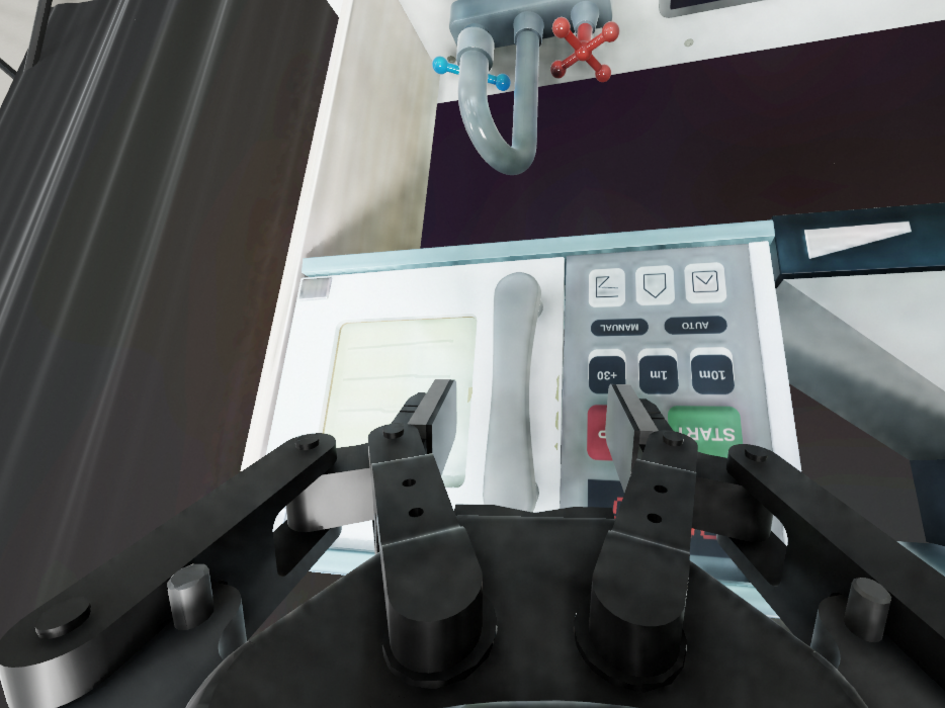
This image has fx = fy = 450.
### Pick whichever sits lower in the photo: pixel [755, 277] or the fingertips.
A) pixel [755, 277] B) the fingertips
B

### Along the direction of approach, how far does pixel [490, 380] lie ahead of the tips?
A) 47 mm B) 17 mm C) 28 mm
A

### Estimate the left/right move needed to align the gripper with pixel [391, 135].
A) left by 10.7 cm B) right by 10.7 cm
A

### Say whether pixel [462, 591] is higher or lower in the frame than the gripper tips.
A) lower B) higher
A

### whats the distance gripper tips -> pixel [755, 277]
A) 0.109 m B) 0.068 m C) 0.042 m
A

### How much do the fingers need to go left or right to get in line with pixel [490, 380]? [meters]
Left by 0.019 m

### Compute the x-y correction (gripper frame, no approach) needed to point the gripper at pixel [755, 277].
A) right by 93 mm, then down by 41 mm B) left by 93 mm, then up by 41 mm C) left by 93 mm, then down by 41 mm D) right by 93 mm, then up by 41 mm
D

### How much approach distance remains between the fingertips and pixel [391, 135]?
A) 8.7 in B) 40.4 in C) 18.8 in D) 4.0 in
A

